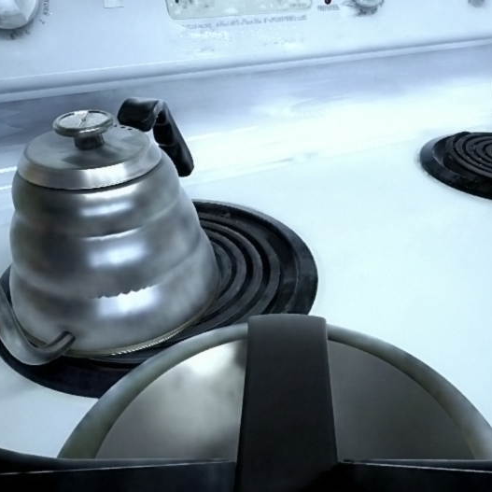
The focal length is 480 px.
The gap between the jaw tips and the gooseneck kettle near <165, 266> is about 9 inches.
